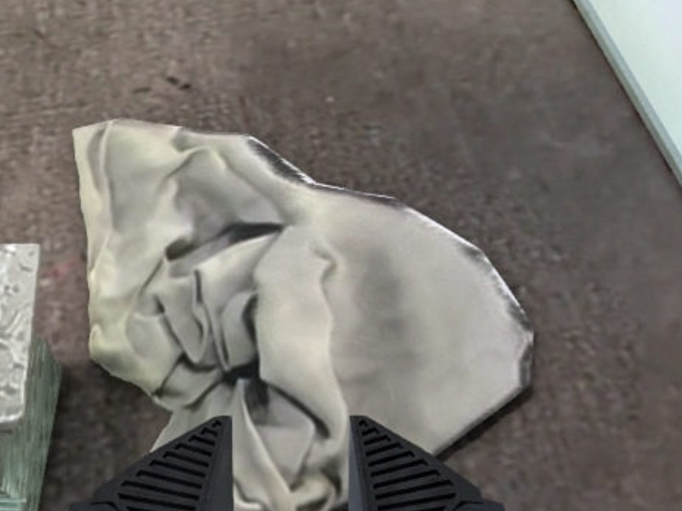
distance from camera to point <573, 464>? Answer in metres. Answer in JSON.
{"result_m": 0.361}
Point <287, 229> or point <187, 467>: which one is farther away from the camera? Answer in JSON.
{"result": "point <287, 229>"}
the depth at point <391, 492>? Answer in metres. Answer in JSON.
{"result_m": 0.181}
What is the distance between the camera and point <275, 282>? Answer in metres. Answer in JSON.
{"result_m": 0.356}
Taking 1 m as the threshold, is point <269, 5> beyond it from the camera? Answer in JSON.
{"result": false}
